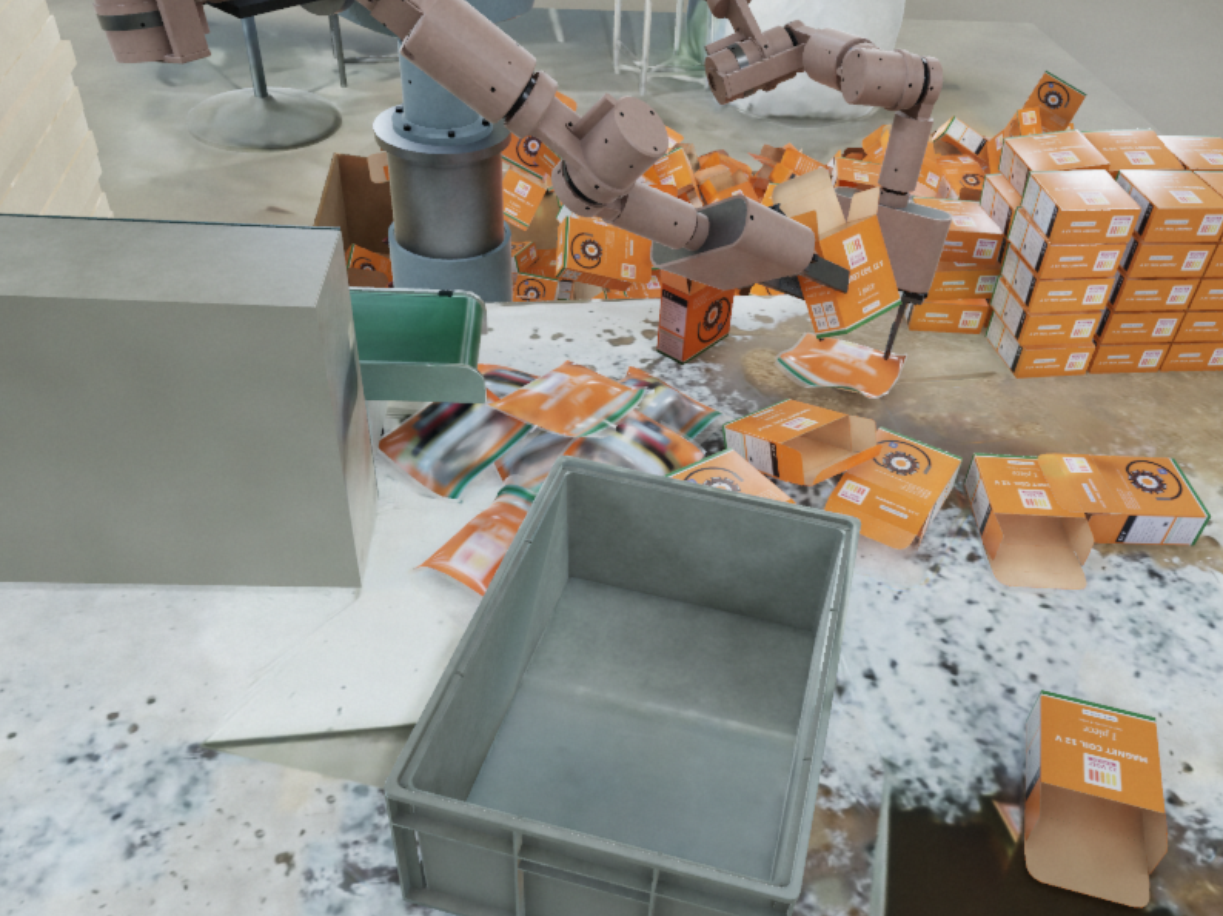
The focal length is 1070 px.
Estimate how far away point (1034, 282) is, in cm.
138.2
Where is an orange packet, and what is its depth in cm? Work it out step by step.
Pixel: (826, 371)
Edge pixels: (779, 354), (897, 379)
Apparent size = √((897 − 779)² + (379 − 354)²) = 121 px
True size ≈ 16.3 cm
Depth = focal length × true size ÷ apparent size = 1070 × 16.3 ÷ 121 = 144.1 cm
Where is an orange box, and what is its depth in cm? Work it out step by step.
Pixel: (1140, 507)
Edge pixels: (1055, 497), (1202, 503)
Apparent size = √((1202 − 1055)² + (503 − 497)²) = 147 px
True size ≈ 17.5 cm
Depth = focal length × true size ÷ apparent size = 1070 × 17.5 ÷ 147 = 127.4 cm
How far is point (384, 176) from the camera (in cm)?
249.3
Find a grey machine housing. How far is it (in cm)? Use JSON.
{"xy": [213, 404], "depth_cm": 91.4}
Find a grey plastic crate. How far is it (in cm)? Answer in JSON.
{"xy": [676, 768], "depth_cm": 95.0}
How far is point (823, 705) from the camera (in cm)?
82.8
